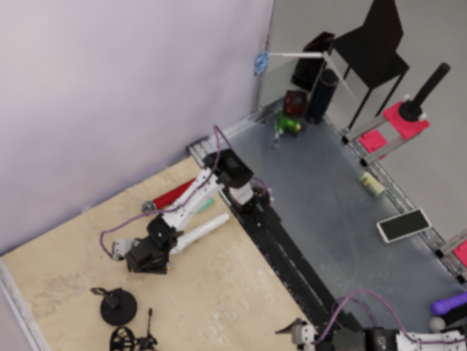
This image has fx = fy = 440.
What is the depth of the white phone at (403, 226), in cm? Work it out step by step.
Actual size ≈ 8.0 cm
Opposite edges: (400, 215), (407, 236)
Size in pixels = √((407 - 400)² + (236 - 215)²) = 22 px
Distance = focal length · actual size / size in pixels = 440 · 8.0 / 22 = 160.0 cm
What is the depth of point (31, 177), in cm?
118.8
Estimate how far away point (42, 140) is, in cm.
109.8
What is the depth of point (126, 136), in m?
1.312
